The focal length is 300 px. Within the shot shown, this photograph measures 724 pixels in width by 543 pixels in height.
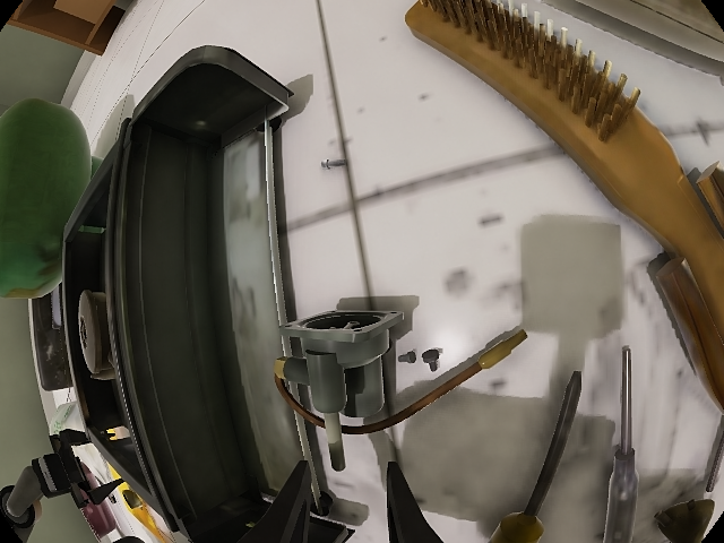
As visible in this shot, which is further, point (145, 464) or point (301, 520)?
point (145, 464)

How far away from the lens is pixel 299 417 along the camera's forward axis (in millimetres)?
141

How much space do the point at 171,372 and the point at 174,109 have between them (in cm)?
15.6

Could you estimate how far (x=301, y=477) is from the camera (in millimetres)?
84

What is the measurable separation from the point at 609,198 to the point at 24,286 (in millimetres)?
563

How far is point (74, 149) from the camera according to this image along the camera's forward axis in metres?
0.235

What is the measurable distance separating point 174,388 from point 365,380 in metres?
0.117

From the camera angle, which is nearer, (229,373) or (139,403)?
(139,403)

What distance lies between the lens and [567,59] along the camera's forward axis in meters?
0.077

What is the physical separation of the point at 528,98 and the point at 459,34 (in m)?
0.049

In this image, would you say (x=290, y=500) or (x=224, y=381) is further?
(x=224, y=381)

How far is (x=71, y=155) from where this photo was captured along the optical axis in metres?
0.231

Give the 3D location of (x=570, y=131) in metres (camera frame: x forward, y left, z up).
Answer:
(0.087, -0.080, 0.054)

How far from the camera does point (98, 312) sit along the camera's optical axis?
0.545ft

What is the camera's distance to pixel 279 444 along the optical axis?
0.493 ft

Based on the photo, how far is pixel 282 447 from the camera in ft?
0.490

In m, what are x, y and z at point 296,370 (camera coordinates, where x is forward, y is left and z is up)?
(0.105, 0.024, -0.037)
